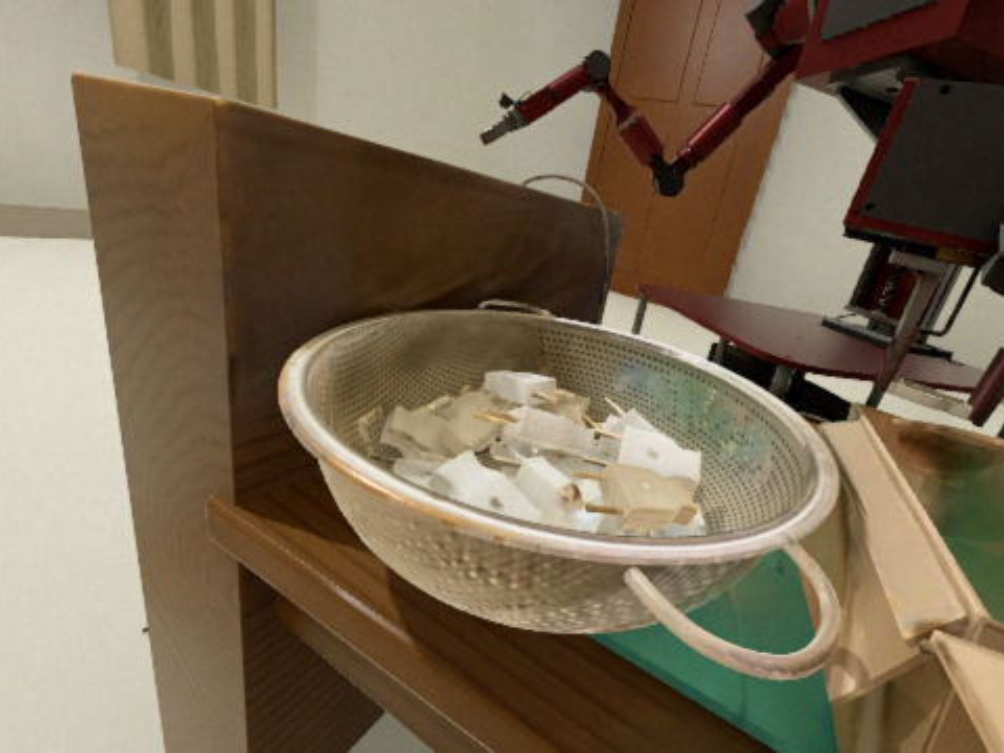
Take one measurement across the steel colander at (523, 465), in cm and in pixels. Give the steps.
Physical size ≈ 17.1 cm
Endpoints: (284, 417), (819, 526)
Apparent size = √((819 − 284)² + (526 − 417)²) = 546 px
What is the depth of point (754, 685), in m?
0.18
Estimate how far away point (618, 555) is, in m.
0.11
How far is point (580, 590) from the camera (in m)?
0.13
